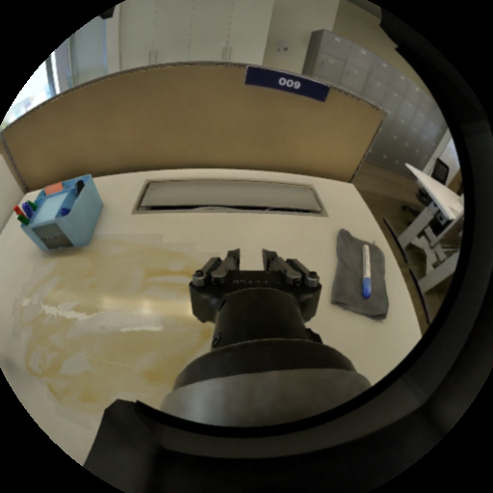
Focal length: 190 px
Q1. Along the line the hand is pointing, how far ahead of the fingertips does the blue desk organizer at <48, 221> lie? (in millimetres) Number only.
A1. 15

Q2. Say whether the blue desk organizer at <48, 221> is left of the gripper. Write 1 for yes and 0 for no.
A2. 1

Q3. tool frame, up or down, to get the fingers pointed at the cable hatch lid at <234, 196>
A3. up

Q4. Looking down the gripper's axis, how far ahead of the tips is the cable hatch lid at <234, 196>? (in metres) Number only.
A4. 0.245

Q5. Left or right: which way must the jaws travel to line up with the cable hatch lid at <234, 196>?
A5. left

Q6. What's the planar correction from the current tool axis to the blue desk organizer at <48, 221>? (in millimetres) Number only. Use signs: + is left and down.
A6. 413, -54

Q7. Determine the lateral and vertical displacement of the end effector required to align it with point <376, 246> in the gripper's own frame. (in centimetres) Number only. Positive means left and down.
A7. -34.0, 5.0

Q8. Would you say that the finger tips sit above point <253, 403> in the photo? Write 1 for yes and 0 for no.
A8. 1

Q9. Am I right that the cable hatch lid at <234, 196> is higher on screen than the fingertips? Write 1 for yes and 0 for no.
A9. 1

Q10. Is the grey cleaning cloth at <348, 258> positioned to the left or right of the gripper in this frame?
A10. right

